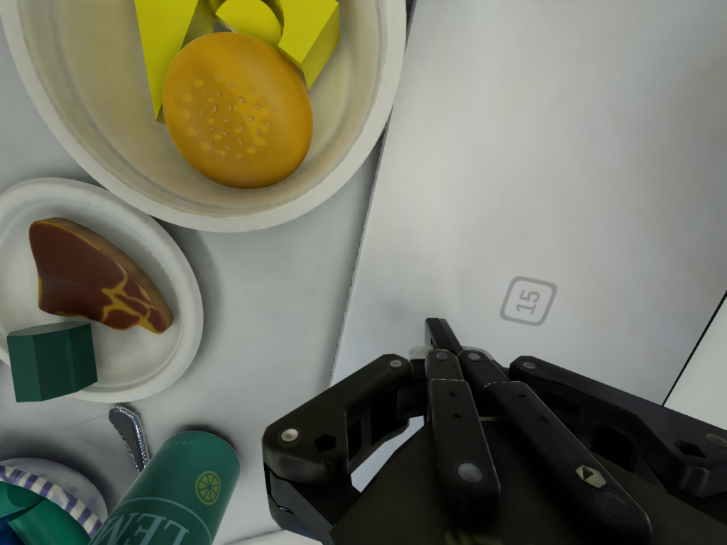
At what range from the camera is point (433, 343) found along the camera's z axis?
143mm

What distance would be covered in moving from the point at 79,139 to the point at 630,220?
0.278m

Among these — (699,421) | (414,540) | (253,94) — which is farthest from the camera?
(253,94)

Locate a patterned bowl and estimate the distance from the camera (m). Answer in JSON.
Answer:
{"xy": [56, 488], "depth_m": 0.224}

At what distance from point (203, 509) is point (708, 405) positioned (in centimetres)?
36.5

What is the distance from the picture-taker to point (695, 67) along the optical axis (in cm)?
16.1

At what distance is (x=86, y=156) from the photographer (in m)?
0.136

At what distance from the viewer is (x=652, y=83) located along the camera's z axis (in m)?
0.163

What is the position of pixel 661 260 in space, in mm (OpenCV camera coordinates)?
(175, -7, 188)

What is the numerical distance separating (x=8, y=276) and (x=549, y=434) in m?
0.310

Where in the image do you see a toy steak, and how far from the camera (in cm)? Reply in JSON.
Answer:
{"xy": [101, 269], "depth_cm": 19.5}

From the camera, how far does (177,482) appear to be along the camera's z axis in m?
0.203

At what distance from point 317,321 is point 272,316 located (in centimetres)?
3.2

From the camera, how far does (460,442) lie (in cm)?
7.6

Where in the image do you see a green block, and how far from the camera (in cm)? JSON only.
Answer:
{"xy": [54, 365], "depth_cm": 19.1}

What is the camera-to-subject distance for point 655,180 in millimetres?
176

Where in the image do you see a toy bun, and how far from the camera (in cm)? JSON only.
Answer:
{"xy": [248, 142], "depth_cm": 15.0}

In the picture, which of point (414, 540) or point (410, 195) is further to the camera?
point (410, 195)

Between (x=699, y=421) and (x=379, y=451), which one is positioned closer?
(x=699, y=421)

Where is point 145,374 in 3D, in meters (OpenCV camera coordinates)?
(-0.153, 0.071, 0.224)

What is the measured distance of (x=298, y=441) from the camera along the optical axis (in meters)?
0.083
